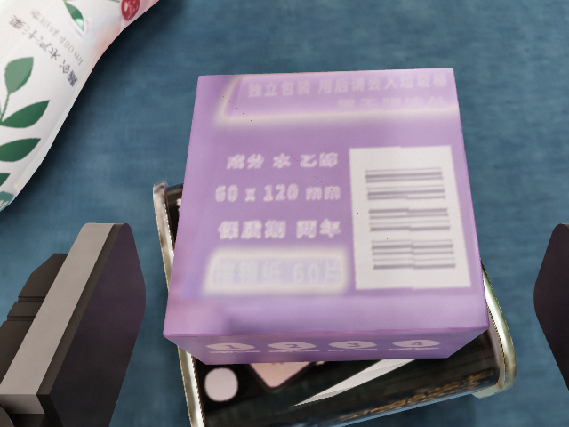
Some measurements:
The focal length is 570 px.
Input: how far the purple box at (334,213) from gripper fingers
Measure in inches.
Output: 0.9
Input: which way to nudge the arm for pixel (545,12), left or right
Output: right
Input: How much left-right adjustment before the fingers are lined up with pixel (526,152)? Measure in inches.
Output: right 3.5
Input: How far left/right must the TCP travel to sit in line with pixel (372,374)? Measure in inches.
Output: right 0.5
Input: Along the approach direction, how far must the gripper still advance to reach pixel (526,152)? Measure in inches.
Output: 5.2
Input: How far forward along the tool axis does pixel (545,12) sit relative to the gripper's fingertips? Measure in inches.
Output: 7.8
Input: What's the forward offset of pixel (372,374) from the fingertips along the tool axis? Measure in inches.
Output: 0.8
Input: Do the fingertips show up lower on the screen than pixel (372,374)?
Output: no
